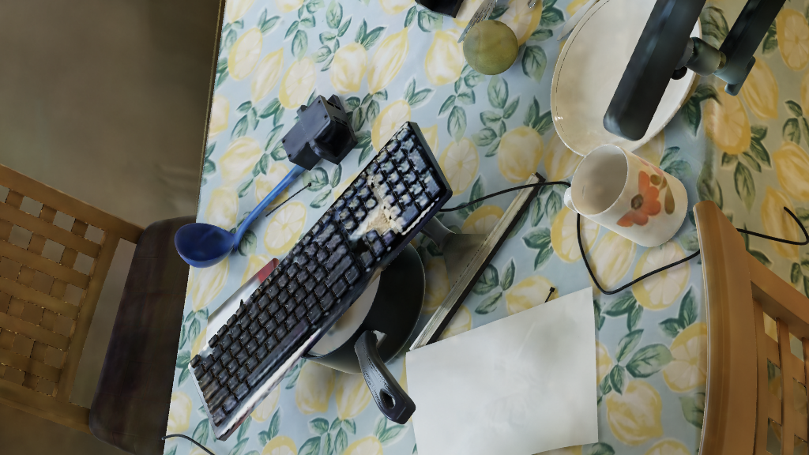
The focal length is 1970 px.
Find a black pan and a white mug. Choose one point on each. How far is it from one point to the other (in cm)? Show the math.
Black pan: at (406, 269), depth ≈ 234.7 cm
White mug: at (611, 190), depth ≈ 213.9 cm
Difference across the image ≈ 24.1 cm
Depth difference = 234.7 − 213.9 = 20.8 cm
Distance = √(difference across the image² + depth difference²) = √(24.1² + 20.8²) = 31.8 cm
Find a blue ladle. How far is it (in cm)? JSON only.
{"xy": [200, 244], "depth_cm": 271.0}
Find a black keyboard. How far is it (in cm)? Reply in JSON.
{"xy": [285, 326], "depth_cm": 238.5}
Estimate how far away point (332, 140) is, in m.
2.588
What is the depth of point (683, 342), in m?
2.050
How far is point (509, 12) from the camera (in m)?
2.438
